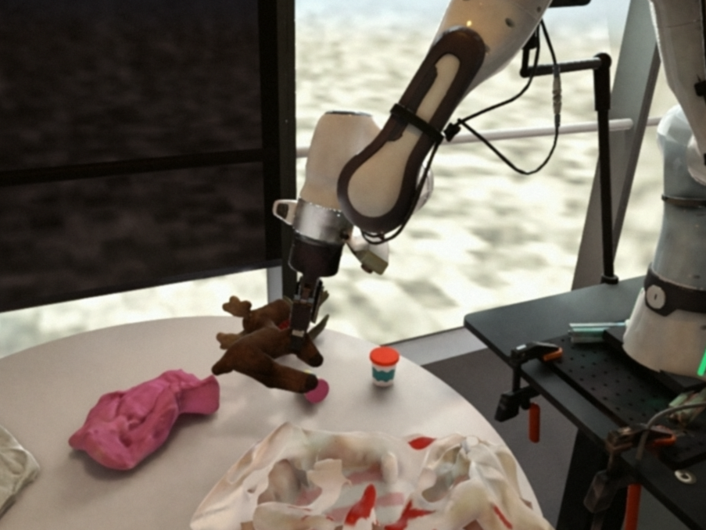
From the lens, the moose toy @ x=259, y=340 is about 90.0 cm away.
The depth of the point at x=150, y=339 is 118.5 cm.
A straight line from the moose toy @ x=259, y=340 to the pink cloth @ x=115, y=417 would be 23.9 cm long.
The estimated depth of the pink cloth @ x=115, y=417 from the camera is 90.6 cm.
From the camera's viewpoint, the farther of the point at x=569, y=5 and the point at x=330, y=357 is the point at x=330, y=357.
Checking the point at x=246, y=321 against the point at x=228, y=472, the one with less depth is the point at x=228, y=472.
